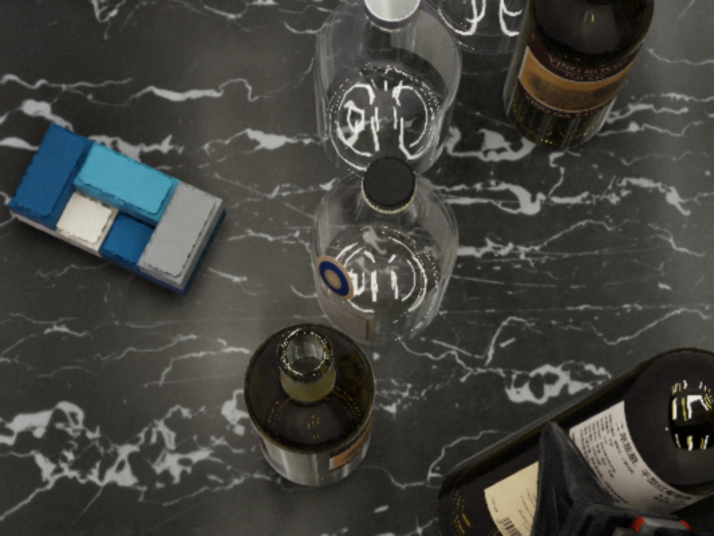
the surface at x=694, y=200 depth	1.187 m
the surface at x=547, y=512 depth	0.879 m
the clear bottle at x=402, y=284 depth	1.016 m
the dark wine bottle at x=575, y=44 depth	1.007 m
